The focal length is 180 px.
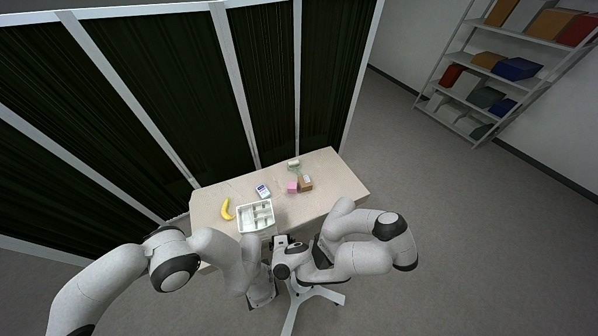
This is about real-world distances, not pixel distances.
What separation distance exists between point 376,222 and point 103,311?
2.663 ft

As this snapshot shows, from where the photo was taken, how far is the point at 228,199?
1.37 metres

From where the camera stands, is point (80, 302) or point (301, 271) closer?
point (80, 302)

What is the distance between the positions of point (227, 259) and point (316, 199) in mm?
846

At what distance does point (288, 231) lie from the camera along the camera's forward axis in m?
1.27

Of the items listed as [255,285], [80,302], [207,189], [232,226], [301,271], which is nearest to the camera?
[80,302]

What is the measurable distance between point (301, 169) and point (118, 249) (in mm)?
1238

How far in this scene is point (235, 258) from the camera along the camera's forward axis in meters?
0.69

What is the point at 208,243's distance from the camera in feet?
1.95

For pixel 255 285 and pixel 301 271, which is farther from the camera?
pixel 255 285

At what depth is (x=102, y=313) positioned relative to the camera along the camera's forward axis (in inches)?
18.16

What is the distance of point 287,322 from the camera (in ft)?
4.39

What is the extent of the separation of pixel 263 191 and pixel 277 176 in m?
0.19

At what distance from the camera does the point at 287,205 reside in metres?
1.37

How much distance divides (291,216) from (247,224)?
13.68 inches

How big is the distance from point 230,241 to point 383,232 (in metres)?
0.55

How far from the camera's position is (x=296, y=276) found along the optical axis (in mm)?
776

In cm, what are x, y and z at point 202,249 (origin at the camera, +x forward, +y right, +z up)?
(58.5, -31.2, -26.5)

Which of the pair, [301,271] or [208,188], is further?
[208,188]

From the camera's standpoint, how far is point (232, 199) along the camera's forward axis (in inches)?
55.04

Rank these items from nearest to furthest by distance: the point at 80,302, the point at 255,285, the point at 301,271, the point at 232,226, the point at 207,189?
the point at 80,302
the point at 301,271
the point at 255,285
the point at 232,226
the point at 207,189

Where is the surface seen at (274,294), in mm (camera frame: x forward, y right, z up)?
(1001, -134, -702)

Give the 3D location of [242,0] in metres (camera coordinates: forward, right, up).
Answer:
(0.986, -0.310, 0.913)
